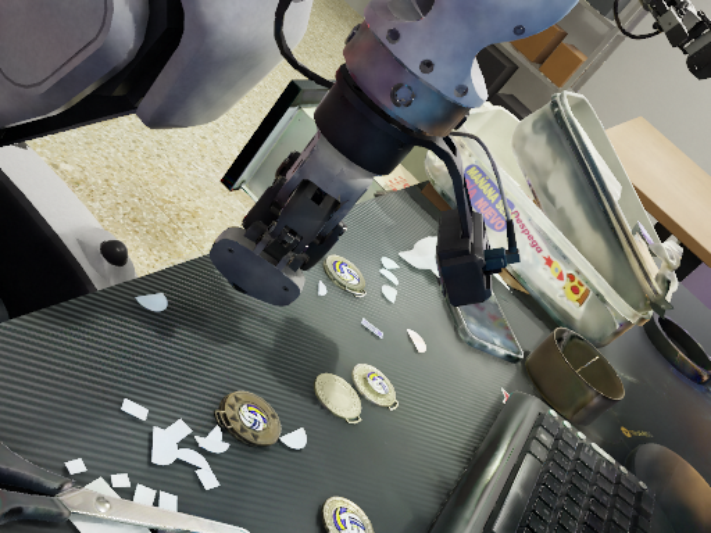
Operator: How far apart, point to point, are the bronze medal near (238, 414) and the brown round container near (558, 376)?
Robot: 35.5 cm
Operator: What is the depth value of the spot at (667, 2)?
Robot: 100.2 cm
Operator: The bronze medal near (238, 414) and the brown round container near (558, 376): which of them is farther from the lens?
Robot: The brown round container
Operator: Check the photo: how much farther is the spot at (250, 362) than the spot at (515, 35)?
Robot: 12.1 cm
